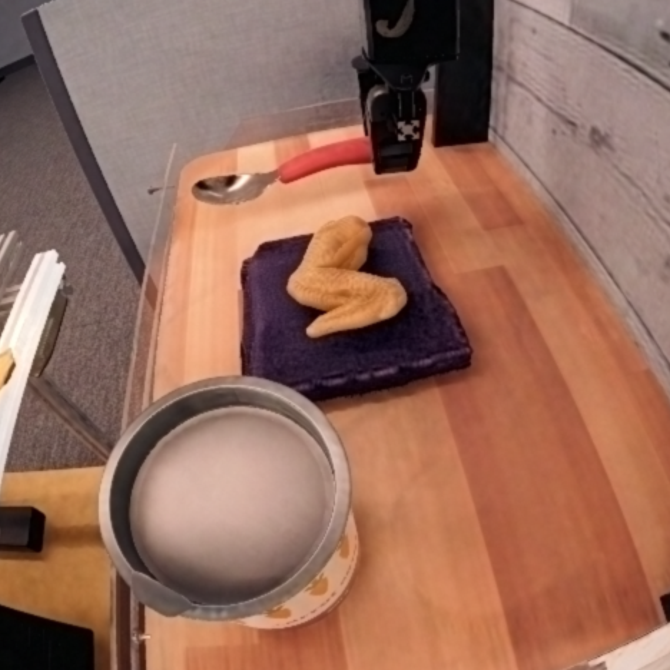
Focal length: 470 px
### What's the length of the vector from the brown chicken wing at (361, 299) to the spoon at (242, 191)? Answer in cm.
about 10.2cm

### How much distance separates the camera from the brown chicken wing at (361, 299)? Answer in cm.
about 20.6cm

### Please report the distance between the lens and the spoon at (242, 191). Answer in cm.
about 25.3cm

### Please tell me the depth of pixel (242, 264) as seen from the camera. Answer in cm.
about 26.8cm

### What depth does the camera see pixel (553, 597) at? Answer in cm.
about 14.6cm

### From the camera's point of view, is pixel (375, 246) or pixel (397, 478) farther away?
pixel (375, 246)

